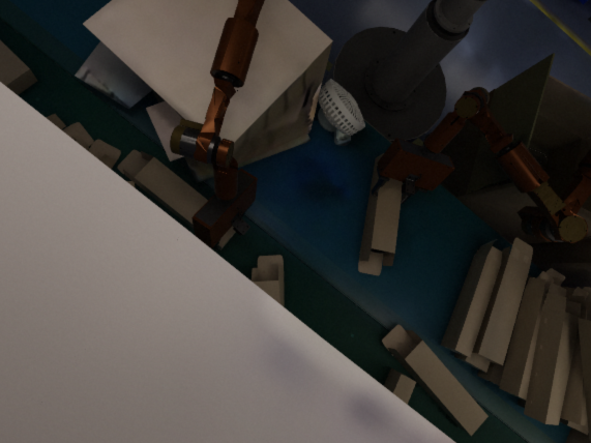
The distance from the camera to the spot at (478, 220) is 1013 millimetres.
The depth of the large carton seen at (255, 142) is 822 millimetres.
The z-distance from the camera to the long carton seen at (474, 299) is 902 millimetres.
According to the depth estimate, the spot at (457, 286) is 972 millimetres from the camera.
